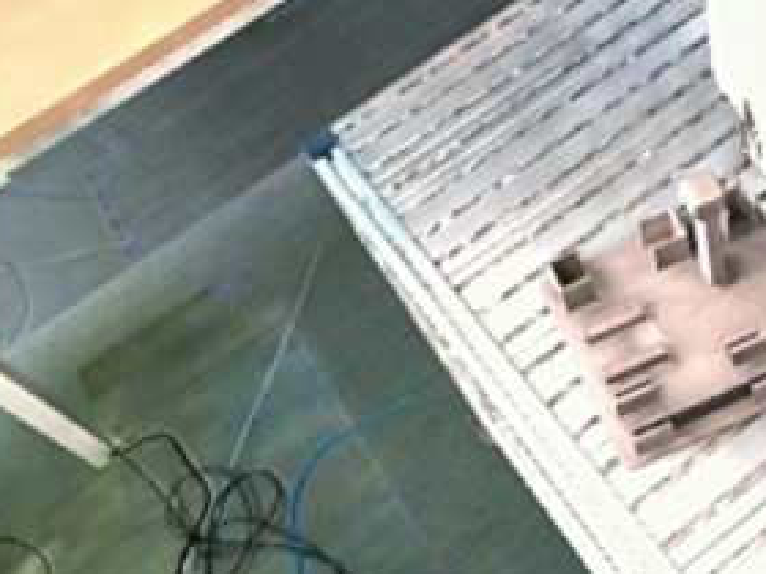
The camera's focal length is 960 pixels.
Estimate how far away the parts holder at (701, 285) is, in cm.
86.7
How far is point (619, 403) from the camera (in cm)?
80.2
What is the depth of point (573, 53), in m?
1.094
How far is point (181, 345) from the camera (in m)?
2.112
